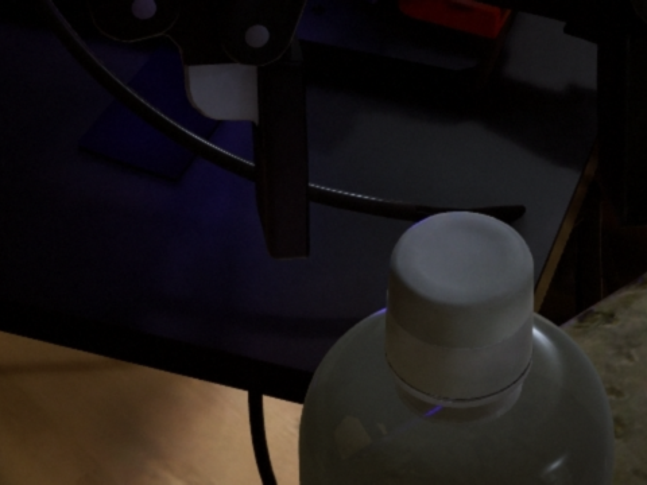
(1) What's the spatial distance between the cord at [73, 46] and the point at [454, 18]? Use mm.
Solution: approximately 136 millimeters
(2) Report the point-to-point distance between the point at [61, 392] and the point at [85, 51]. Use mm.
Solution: approximately 955 millimeters
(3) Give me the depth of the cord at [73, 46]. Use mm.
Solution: approximately 875 millimeters
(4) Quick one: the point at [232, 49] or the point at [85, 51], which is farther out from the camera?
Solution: the point at [85, 51]
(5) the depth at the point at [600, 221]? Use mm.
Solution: approximately 940 millimeters
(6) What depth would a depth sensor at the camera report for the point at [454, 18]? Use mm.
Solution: approximately 929 millimeters
